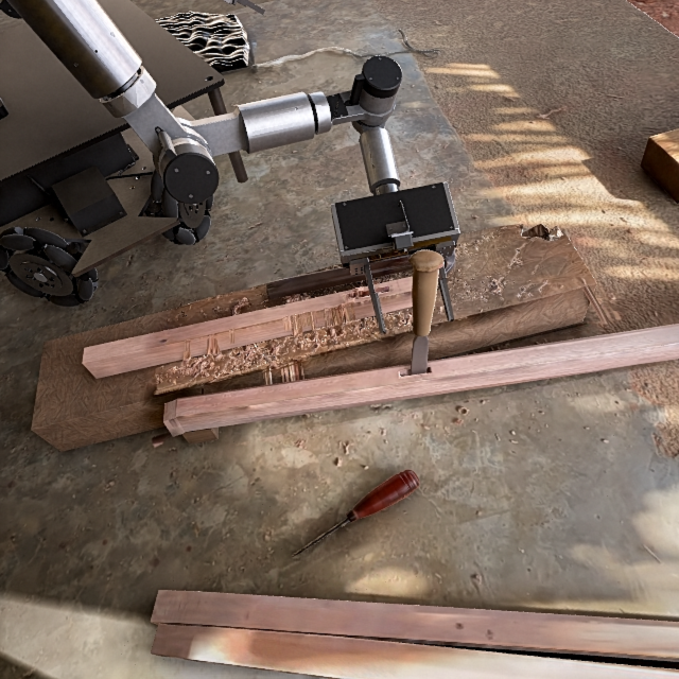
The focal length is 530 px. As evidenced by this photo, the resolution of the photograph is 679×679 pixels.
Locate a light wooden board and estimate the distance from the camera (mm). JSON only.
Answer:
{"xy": [247, 611], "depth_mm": 642}

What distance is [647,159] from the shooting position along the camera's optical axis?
105.5 cm

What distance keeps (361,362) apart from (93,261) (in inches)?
18.36

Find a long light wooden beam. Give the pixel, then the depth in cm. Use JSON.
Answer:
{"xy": [324, 400], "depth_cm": 76.8}

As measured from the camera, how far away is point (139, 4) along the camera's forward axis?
73.40 inches

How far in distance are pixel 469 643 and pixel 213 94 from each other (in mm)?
816

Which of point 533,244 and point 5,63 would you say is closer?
point 533,244

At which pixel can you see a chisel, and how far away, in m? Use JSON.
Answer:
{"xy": [423, 298], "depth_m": 0.661}

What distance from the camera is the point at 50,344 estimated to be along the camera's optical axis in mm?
863

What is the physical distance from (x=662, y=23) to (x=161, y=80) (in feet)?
5.227

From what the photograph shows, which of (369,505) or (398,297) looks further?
(398,297)

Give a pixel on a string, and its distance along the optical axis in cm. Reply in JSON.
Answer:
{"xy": [290, 57], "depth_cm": 148.5}

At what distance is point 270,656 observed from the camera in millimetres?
613

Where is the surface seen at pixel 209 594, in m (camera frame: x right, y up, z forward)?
(-0.162, -0.317, 0.660)

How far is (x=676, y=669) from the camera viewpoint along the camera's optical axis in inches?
21.92

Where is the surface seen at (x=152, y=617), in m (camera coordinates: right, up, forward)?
(-0.231, -0.344, 0.655)

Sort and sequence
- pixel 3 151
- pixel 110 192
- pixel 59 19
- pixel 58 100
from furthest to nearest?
pixel 110 192
pixel 58 100
pixel 3 151
pixel 59 19

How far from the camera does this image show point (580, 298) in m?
0.805

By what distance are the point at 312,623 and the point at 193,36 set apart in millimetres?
1661

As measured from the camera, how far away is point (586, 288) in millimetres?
786

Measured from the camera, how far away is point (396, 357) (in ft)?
2.691
